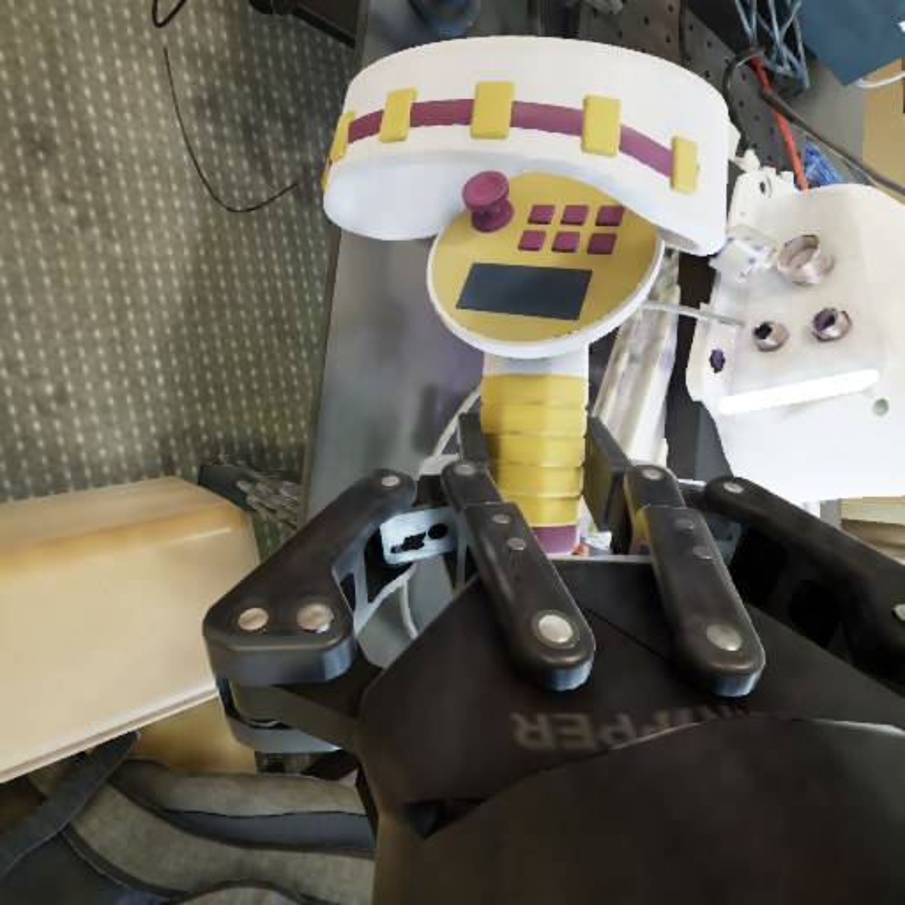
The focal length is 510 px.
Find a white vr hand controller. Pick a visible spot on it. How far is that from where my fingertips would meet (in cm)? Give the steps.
Where the fingertips would meet: at (526, 439), depth ≈ 17.5 cm
White vr hand controller: at (425, 147), depth ≈ 8.8 cm
Forward = object depth - fingertip depth = 8.8 - 17.5 = -8.7 cm
Right of the fingertips ≈ -3.0 cm
Down from the fingertips ≈ -4.8 cm
Total distance = sqrt(forward^2 + right^2 + down^2) = sqrt((-8.7)^2 + (-3.0)^2 + (-4.8)^2) = 10.4 cm
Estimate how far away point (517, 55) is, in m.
0.084
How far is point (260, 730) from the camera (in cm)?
8.7
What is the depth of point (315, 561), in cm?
9.5
